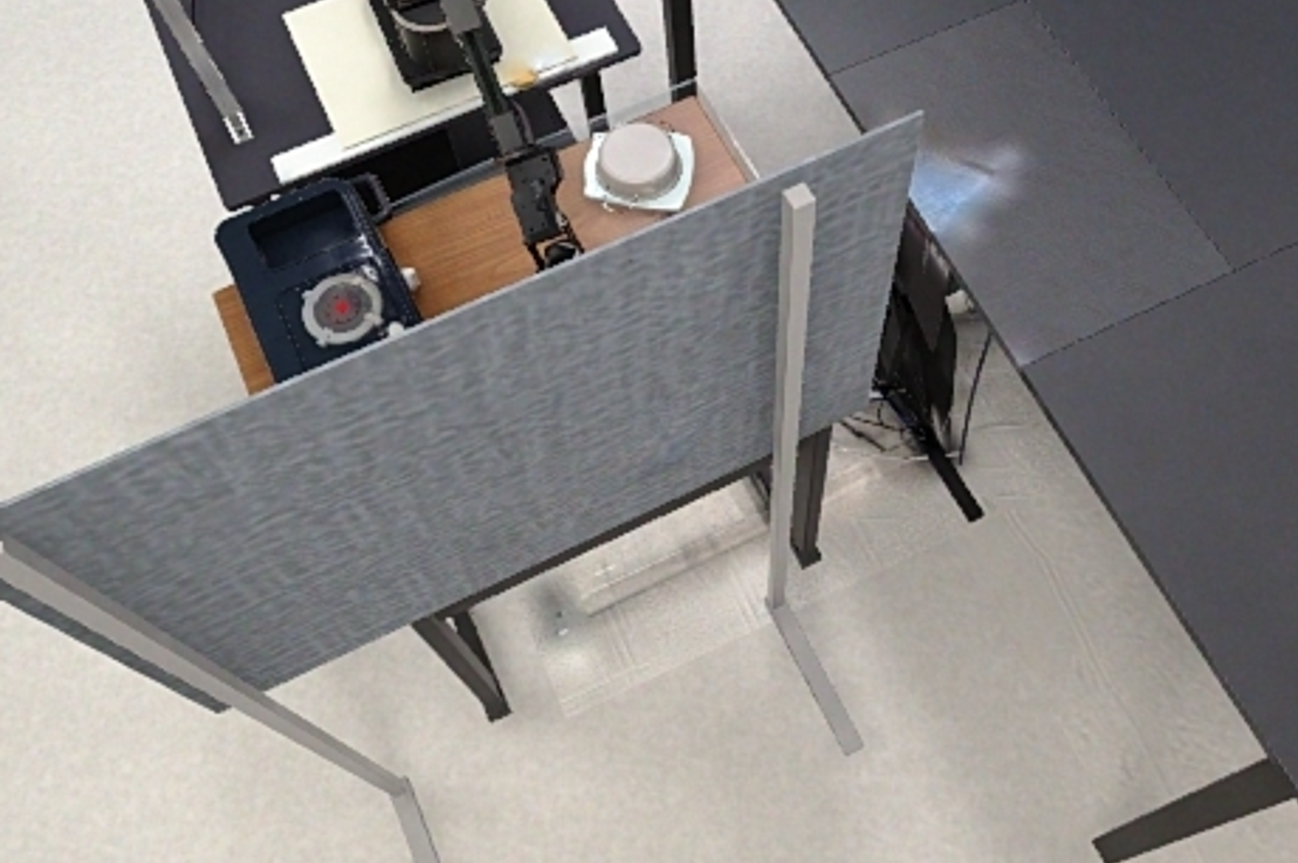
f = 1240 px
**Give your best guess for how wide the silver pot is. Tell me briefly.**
Approximately 0.3 ft.

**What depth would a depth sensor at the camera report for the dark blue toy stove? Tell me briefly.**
The camera is 4.4 ft from the dark blue toy stove.

